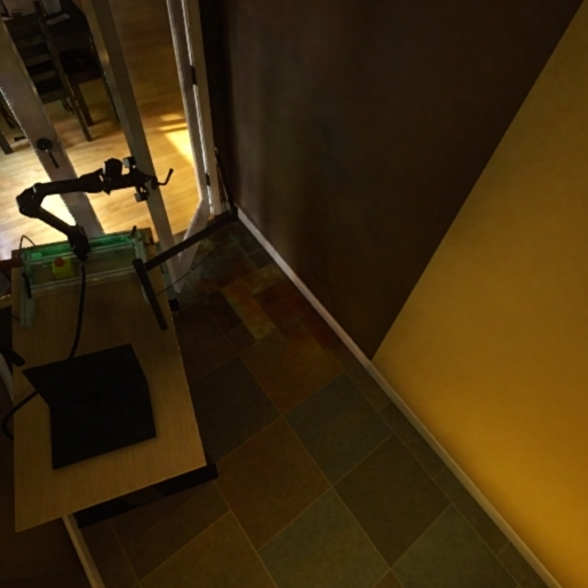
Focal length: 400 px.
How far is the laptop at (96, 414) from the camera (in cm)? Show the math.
True size ≈ 36.6 cm
Edge pixels: (78, 356), (108, 452)
Size in the image = √((108 − 78)² + (452 − 356)²) = 101 px
Distance = focal length × true size ÷ size in the image = 400 × 36.6 ÷ 101 = 145.0 cm
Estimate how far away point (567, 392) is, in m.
1.400
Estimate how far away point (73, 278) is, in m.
1.766
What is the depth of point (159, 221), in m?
2.074
